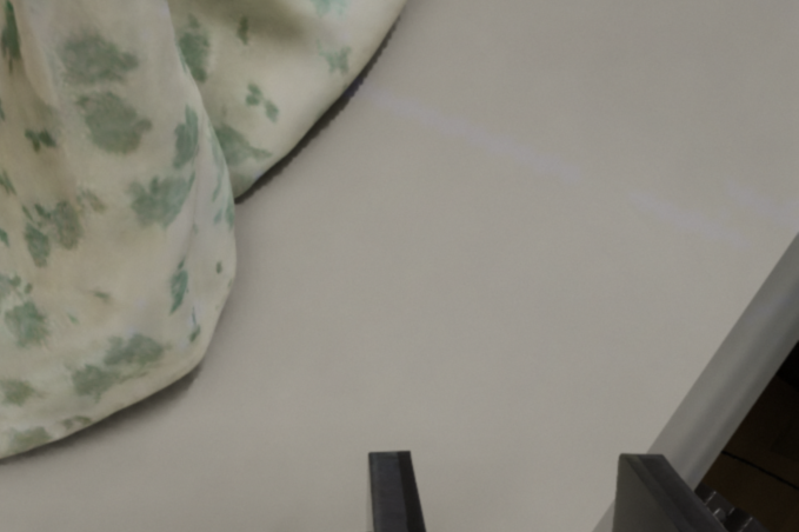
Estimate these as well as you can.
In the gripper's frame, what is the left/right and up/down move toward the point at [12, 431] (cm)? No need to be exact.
left: 11 centimeters and down: 2 centimeters
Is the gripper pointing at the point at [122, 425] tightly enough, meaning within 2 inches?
no
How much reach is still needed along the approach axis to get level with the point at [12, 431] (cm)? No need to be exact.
8 centimeters
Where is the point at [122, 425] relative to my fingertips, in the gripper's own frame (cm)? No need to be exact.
left: 9 centimeters, down: 2 centimeters and forward: 10 centimeters
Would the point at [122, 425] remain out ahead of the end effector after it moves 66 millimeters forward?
yes
